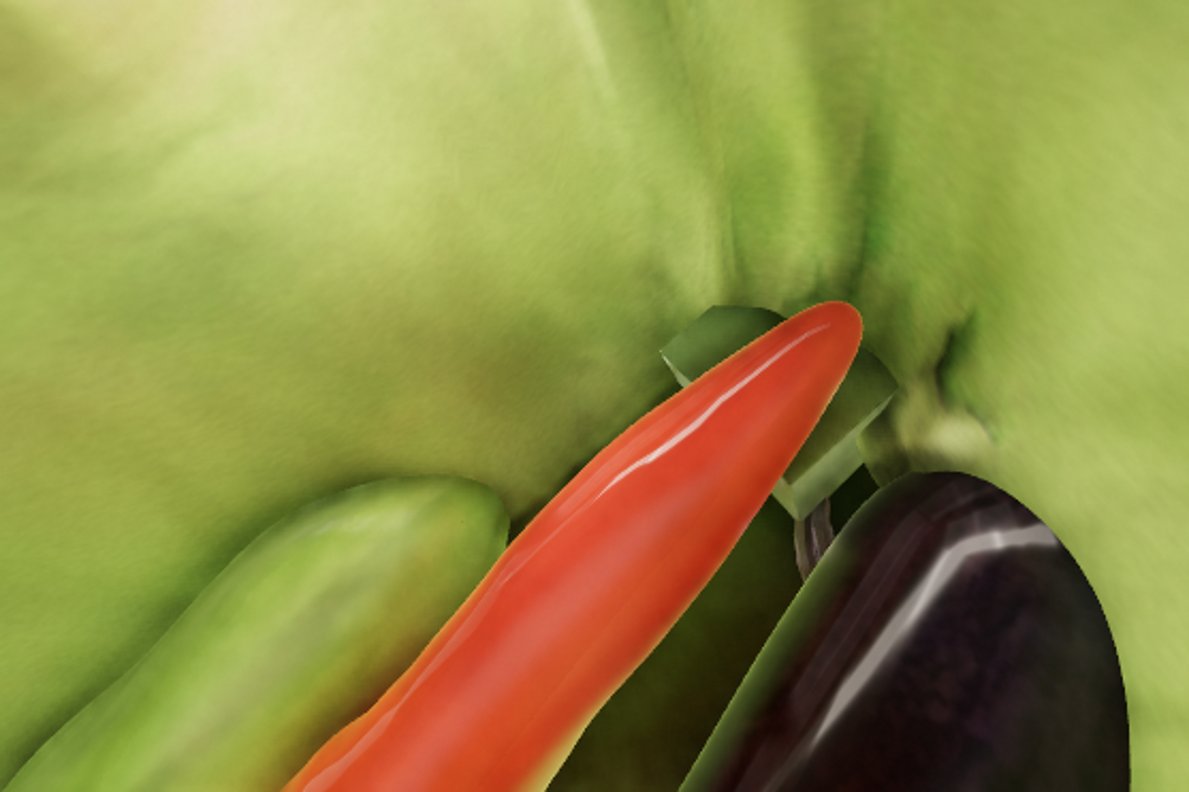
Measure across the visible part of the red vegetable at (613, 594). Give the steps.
True span: about 2.3 cm
Edge pixels: (533, 520), (661, 638)
Span in pixels = sqrt((661 - 533)^2 + (638 - 520)^2) = 174 px
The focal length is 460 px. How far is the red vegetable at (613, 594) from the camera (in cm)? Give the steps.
Distance = focal length * true span / span in pixels = 460 * 2.3 / 174 = 6.1 cm
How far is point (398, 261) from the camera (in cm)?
7.1
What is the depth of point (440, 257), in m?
0.074
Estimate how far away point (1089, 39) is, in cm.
3.5
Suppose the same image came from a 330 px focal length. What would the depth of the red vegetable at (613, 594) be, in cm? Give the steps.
Distance = focal length * true span / span in pixels = 330 * 2.3 / 174 = 4.4 cm
